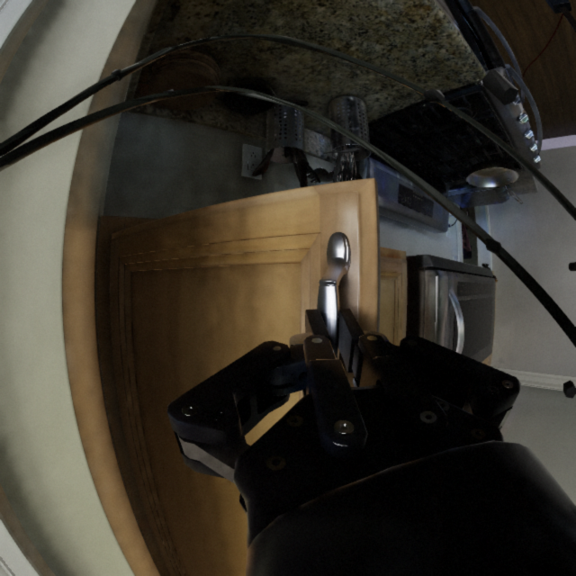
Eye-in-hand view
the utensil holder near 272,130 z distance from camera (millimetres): 756
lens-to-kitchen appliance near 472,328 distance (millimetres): 910
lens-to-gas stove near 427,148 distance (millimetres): 953
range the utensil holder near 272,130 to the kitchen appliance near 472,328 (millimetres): 977
